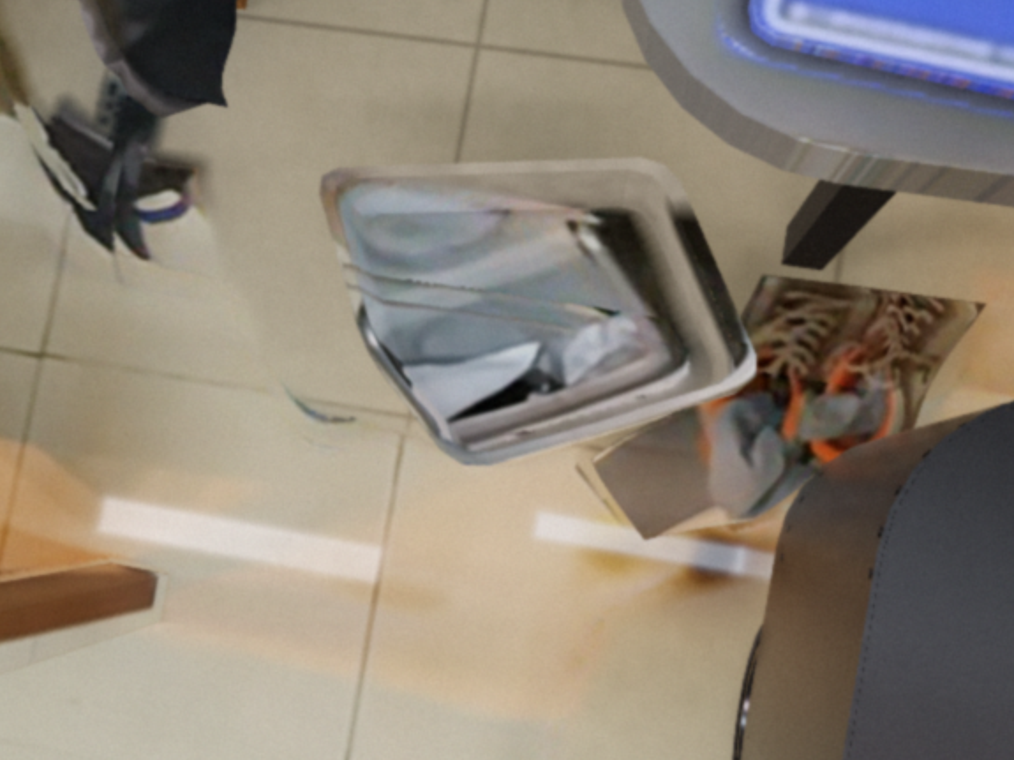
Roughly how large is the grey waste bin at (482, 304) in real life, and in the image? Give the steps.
Real size: about 24.7 cm
Opposite edges: (359, 334), (703, 233)
Size in pixels = sqrt((703 - 359)^2 + (334 - 233)^2) = 359 px
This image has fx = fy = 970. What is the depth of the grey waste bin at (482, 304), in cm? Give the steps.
Distance from the camera = focal length * real size / size in pixels = 970 * 24.7 / 359 = 66.7 cm
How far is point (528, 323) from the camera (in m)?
0.725
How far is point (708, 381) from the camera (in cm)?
72.7
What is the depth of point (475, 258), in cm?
74.4
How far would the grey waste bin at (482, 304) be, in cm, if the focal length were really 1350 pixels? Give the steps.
Distance from the camera = focal length * real size / size in pixels = 1350 * 24.7 / 359 = 92.9 cm
